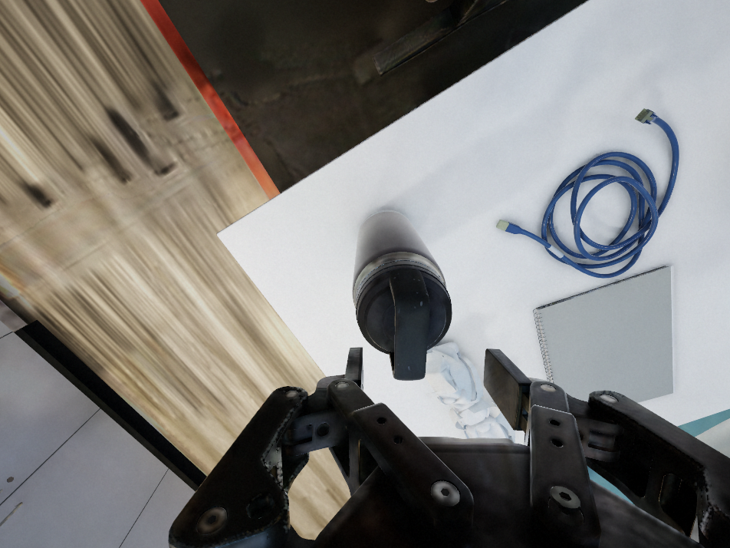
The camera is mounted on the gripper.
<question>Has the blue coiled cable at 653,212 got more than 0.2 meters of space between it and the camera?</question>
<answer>yes</answer>
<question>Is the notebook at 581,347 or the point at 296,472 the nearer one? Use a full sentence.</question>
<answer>In the comparison between the notebook at 581,347 and the point at 296,472, the closer to the camera is the point at 296,472.</answer>
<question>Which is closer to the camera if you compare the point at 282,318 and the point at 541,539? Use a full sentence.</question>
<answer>Out of the point at 282,318 and the point at 541,539, closest to the camera is the point at 541,539.</answer>
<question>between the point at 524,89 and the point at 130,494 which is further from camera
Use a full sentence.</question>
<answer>Of the point at 524,89 and the point at 130,494, the one with the larger depth is the point at 130,494.</answer>
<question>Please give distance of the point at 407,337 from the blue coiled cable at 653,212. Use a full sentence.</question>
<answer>A string stretched from the point at 407,337 to the blue coiled cable at 653,212 would measure 0.428 meters.</answer>
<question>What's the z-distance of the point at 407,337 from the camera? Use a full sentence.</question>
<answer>Relative to the camera, the point at 407,337 sits at a depth of 0.196 meters.</answer>
